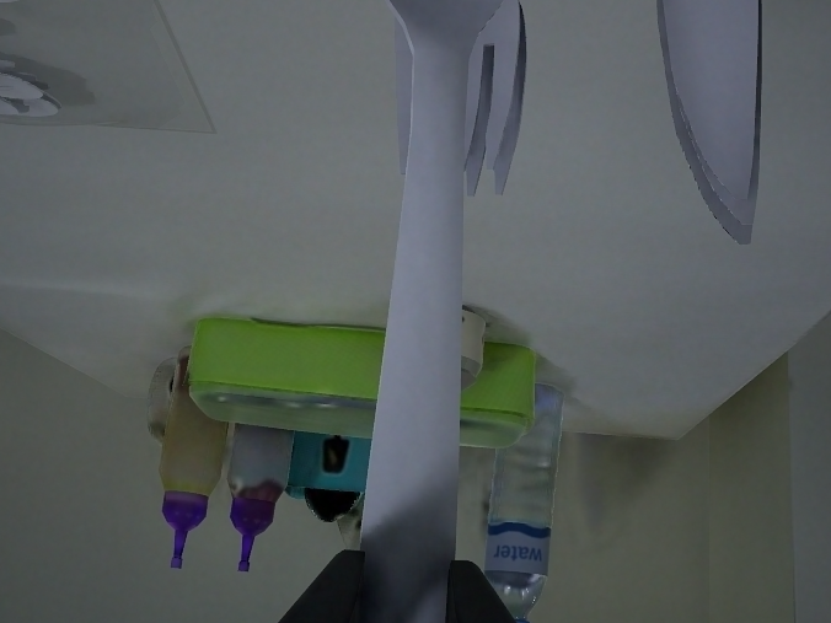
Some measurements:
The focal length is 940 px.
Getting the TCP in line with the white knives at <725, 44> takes 5.3 cm right and 5.2 cm up.
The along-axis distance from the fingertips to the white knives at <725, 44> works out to 8.5 cm.
